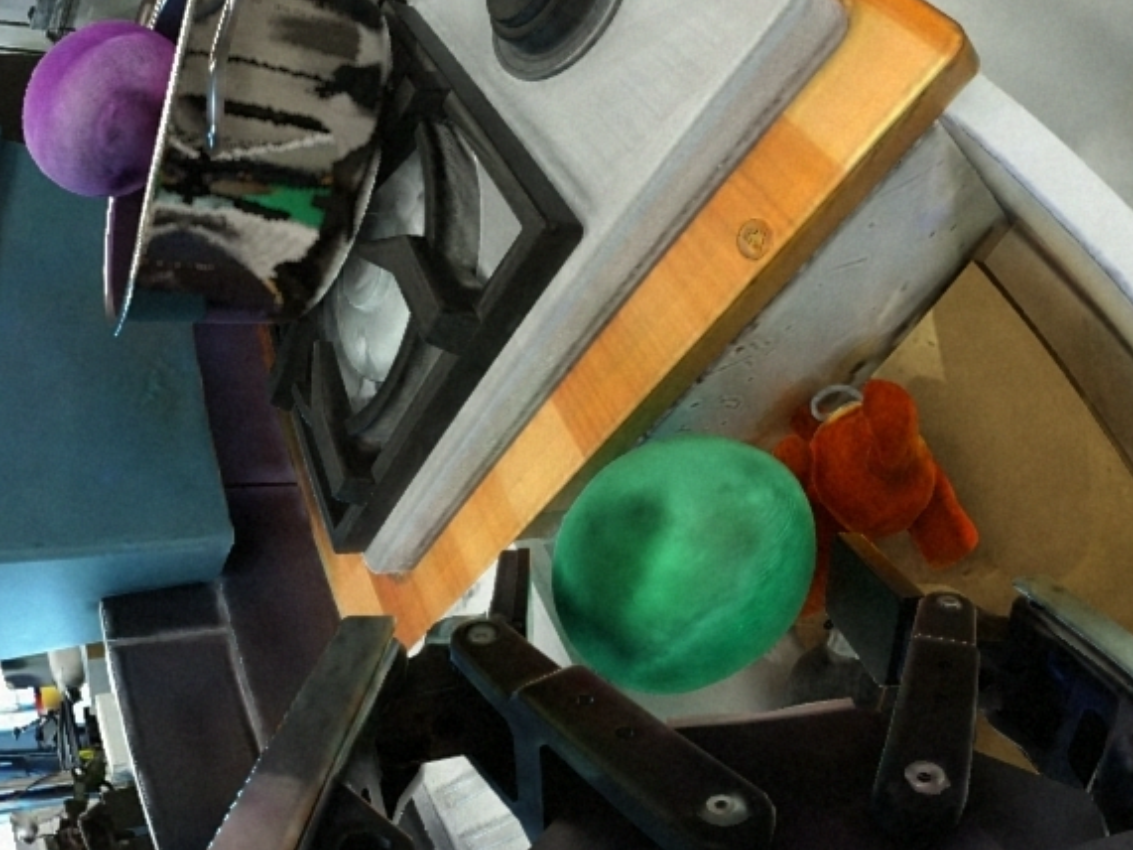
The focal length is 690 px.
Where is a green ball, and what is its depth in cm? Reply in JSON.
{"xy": [711, 549], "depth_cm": 13.4}
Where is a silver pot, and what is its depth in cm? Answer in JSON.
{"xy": [286, 52], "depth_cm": 14.4}
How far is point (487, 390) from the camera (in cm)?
17.5
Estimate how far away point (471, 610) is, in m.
0.204
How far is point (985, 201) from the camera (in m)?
0.151
